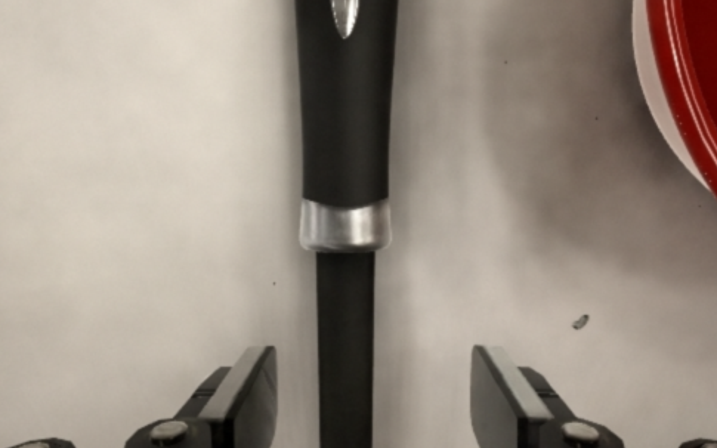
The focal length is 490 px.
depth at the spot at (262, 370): 10.7 cm.
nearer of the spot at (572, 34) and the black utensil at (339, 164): The black utensil at (339, 164).
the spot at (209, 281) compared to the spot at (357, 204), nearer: The spot at (357, 204).
